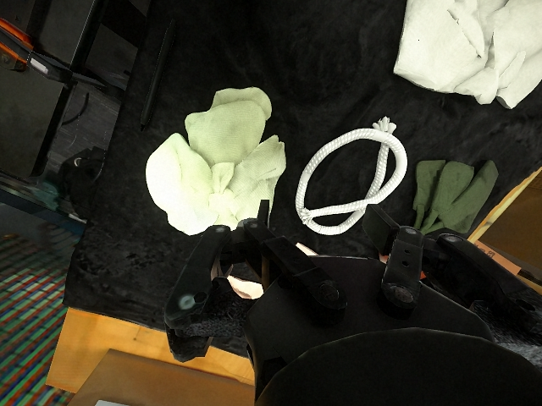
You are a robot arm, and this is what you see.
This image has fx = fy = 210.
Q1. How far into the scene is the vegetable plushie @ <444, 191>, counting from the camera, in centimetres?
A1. 30.3 cm

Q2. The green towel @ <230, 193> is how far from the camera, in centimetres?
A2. 27.9 cm

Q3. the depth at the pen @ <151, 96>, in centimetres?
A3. 27.4 cm

